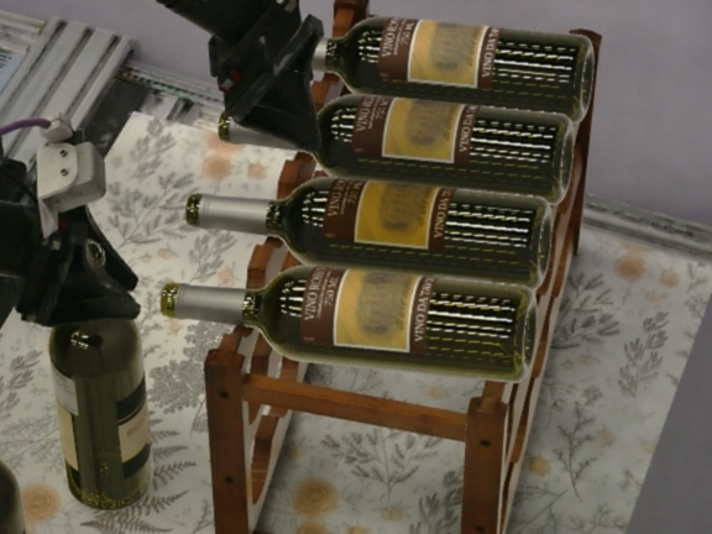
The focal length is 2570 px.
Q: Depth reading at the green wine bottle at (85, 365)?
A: 2.06 m
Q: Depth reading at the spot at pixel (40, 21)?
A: 2.61 m
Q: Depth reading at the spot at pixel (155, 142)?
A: 2.50 m
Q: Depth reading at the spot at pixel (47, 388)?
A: 2.29 m
